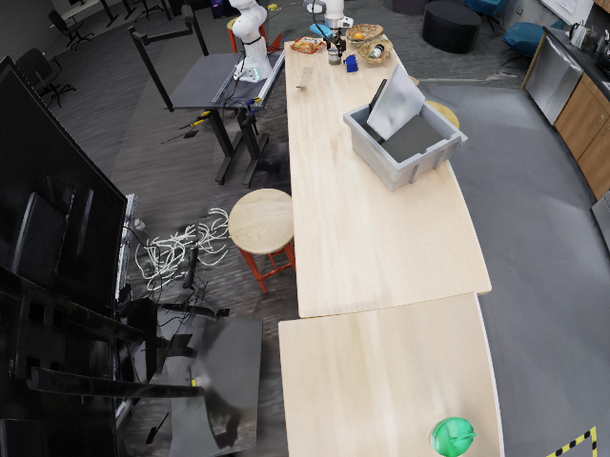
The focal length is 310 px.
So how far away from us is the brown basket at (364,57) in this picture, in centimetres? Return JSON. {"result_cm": 132}
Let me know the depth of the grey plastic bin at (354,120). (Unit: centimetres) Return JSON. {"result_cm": 97}
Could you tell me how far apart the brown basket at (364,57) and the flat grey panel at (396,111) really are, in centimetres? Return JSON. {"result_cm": 54}
